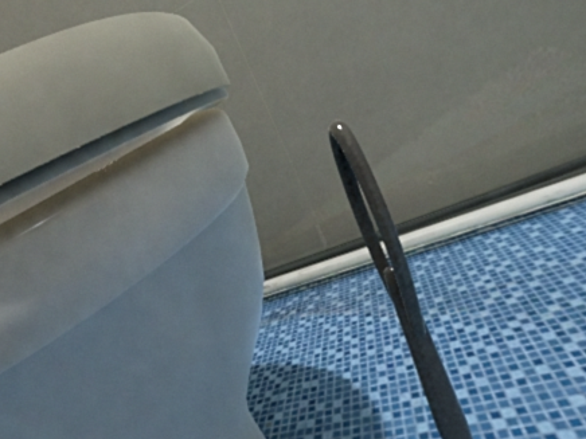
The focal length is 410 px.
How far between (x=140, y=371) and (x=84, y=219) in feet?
0.306

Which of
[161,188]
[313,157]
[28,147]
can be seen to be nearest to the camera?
[28,147]

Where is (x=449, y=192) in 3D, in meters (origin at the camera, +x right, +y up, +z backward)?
(0.333, 0.051, -0.923)

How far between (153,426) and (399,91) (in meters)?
0.792

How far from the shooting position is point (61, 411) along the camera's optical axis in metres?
0.190

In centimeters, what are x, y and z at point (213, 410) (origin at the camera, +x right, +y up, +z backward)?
(-5.7, -13.7, -27.4)

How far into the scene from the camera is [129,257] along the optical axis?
7.04 inches

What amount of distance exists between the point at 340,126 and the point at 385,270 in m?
0.063

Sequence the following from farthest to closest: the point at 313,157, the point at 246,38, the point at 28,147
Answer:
the point at 313,157 > the point at 246,38 > the point at 28,147

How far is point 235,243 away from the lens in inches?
9.91

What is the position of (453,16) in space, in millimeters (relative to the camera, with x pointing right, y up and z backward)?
(287, 360, -816)

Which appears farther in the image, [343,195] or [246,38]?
[343,195]

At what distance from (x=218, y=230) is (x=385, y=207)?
110 mm

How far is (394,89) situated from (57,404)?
0.824 meters

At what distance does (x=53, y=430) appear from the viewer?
0.193m

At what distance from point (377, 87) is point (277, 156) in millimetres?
245

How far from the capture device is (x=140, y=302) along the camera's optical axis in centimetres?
19.4

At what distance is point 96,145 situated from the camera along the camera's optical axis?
0.167 metres

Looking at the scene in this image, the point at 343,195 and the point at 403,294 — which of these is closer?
the point at 403,294

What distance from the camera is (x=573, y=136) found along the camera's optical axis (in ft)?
2.826

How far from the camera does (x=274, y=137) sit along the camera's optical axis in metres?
0.922

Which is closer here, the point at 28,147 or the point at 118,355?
the point at 28,147

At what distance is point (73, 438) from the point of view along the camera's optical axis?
0.664 ft
